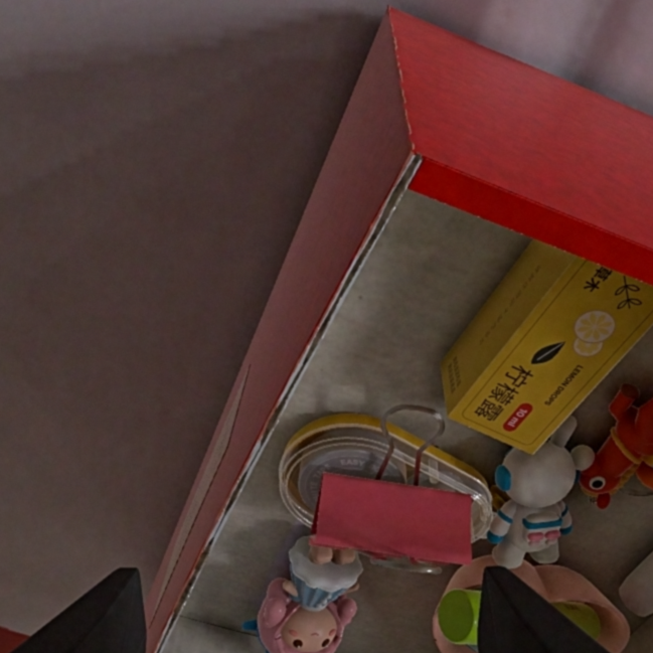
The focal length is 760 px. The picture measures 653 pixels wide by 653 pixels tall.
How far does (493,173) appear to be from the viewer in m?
0.111

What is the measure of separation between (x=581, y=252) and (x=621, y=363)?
0.144 metres

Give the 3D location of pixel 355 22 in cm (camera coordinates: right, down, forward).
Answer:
(0.8, -7.9, 20.0)

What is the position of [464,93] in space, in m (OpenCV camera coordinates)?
(0.026, -0.044, 0.144)

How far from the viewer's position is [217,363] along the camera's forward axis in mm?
266

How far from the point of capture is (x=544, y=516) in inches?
9.98

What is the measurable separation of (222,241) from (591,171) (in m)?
0.136

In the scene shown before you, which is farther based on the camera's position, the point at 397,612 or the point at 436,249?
the point at 397,612

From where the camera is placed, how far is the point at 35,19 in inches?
8.51

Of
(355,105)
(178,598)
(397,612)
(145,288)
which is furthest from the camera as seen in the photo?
(397,612)

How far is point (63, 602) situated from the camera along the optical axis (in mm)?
357

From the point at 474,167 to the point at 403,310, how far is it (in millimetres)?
127

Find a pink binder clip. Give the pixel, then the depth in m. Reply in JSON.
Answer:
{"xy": [414, 528], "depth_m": 0.243}

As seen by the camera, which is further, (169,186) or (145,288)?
(145,288)

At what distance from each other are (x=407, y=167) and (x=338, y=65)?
0.366ft

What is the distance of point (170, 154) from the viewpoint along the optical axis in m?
0.231

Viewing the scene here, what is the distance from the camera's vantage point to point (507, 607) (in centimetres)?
9.3

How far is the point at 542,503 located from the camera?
0.251 metres
